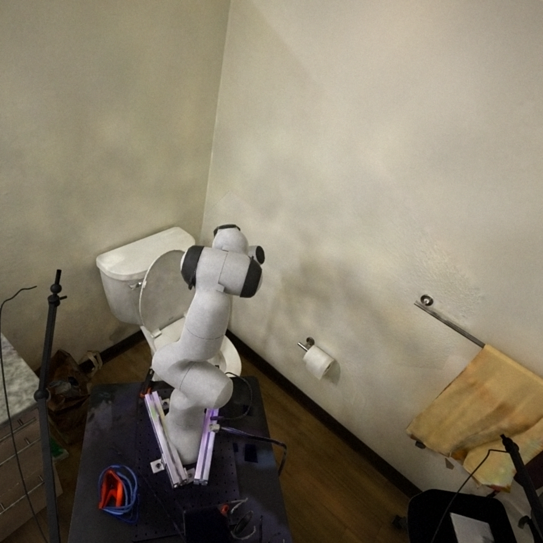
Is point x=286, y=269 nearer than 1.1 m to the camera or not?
No
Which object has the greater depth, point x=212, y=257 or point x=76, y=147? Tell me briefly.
Point x=76, y=147 is deeper.
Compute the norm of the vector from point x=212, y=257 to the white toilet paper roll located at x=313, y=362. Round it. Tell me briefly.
Approximately 1.1 m.
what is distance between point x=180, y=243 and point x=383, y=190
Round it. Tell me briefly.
Straight line: 1.0 m.
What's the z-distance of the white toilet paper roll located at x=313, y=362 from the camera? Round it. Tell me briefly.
Looks like 1.9 m.
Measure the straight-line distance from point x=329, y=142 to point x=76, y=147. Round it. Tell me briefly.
I get 1.0 m.
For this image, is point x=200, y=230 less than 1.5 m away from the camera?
No
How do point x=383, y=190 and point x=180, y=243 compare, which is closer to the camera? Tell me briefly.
Looks like point x=383, y=190.
